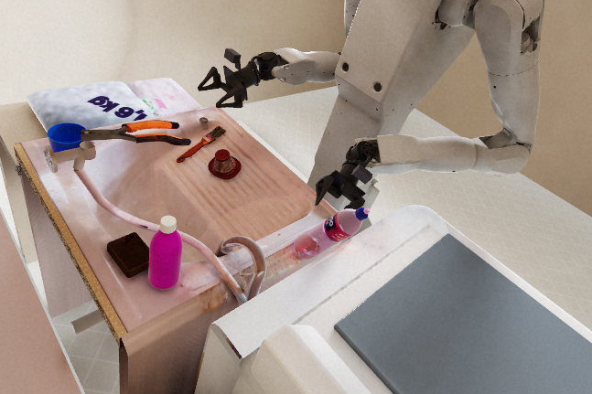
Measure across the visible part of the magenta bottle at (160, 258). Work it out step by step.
Real size ~ 6.1 cm
Edges: (149, 258), (180, 260)
Size in pixels = sqrt((180 - 149)**2 + (260 - 258)**2) = 31 px
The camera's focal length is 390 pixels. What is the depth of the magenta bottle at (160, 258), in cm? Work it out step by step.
Distance from the camera = focal length * real size / size in pixels = 390 * 6.1 / 31 = 76.7 cm
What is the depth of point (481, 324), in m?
0.732
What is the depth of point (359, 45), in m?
1.049
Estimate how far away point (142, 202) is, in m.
1.254
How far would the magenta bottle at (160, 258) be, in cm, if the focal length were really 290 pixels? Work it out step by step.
Distance from the camera = focal length * real size / size in pixels = 290 * 6.1 / 31 = 57.1 cm
